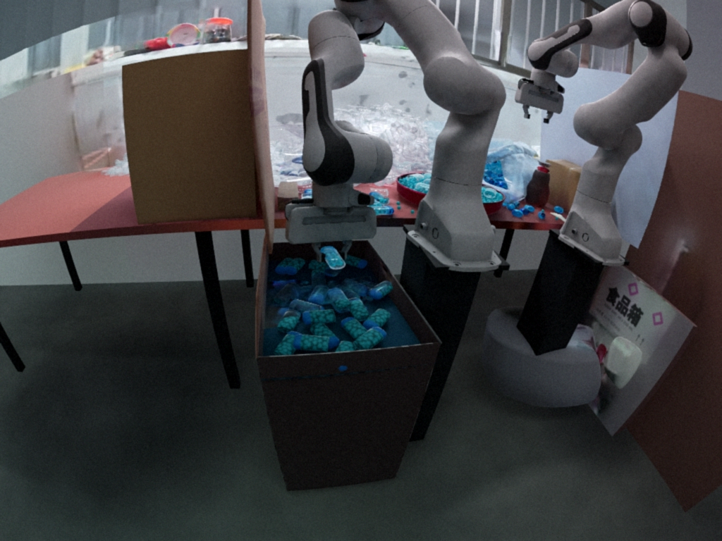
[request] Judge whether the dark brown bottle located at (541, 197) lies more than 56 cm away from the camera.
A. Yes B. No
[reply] A
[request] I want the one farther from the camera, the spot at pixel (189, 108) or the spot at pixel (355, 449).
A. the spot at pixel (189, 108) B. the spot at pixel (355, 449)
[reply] B
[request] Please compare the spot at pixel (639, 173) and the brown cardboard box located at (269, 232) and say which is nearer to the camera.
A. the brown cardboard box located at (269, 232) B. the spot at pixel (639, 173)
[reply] A
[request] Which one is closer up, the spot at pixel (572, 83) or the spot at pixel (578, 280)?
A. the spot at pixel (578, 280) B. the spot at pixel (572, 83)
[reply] A
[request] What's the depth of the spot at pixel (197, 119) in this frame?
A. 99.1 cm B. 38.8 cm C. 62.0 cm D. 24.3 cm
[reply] C
